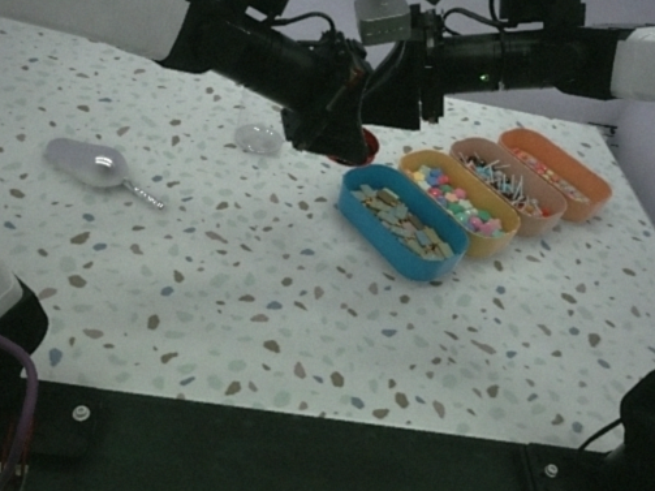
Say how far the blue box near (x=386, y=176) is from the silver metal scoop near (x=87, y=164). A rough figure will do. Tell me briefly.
Somewhere around 40 cm.
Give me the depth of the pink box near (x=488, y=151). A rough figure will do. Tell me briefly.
Its depth is about 105 cm.
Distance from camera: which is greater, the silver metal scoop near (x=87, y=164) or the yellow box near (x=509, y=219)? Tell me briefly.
Looks like the yellow box.
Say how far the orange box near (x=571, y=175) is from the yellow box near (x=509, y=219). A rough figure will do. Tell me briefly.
22 cm or so.
